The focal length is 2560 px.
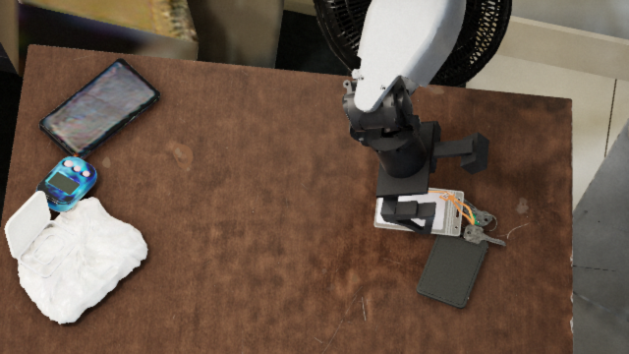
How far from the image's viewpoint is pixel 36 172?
10.551 feet

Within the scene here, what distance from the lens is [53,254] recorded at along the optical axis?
3125mm

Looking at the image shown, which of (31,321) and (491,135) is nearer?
(31,321)

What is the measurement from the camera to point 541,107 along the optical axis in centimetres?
334.4

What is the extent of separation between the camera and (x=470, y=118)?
3324 mm

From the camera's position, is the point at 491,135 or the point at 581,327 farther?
the point at 581,327

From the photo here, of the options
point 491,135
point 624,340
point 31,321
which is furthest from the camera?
point 624,340

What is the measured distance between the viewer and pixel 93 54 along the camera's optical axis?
332.0 cm

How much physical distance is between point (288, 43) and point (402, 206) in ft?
3.792

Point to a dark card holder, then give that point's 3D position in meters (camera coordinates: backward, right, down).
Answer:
[450,279], at (-3.185, 0.170, 0.128)

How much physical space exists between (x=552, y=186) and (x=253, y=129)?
39.1 centimetres

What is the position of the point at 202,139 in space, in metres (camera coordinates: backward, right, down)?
(-3.267, -0.142, -0.048)

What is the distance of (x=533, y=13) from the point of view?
4202mm

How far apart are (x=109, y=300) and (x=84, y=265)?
54 mm

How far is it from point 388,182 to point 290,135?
0.196 m

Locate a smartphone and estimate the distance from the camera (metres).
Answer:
[74,124], 3.243 metres

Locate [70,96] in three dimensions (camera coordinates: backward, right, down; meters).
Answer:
(-3.266, -0.312, -0.102)

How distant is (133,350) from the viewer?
3.095m

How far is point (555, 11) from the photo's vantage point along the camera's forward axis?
4186 millimetres
